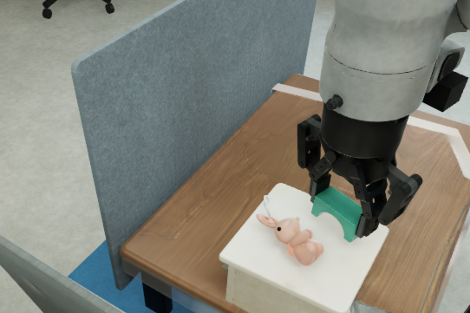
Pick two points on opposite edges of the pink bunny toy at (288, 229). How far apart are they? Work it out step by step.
Real size ~ 3.4 cm
Opposite edges: (278, 240), (300, 218)
Size in the image = sqrt((300 - 278)**2 + (240 - 218)**2) = 31 px
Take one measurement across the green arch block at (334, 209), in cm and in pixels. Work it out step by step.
Real size ~ 5.8 cm
Opposite edges: (316, 195), (357, 226)
Size in the image = sqrt((357 - 316)**2 + (226 - 195)**2) = 51 px
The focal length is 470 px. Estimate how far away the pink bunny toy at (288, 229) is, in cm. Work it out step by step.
Depth = focal length * real size / size in the image = 470 * 3.4 / 31 = 51.5 cm
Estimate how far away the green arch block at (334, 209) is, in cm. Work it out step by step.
Depth = focal length * real size / size in the image = 470 * 5.8 / 51 = 53.5 cm
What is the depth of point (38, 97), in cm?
219.1
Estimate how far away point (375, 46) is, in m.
0.35
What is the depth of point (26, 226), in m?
1.62
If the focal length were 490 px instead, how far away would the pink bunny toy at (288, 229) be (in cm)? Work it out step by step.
Depth = focal length * real size / size in the image = 490 * 3.4 / 31 = 53.7 cm
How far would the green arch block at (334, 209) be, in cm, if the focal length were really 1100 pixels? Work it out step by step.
Depth = focal length * real size / size in the image = 1100 * 5.8 / 51 = 125.1 cm
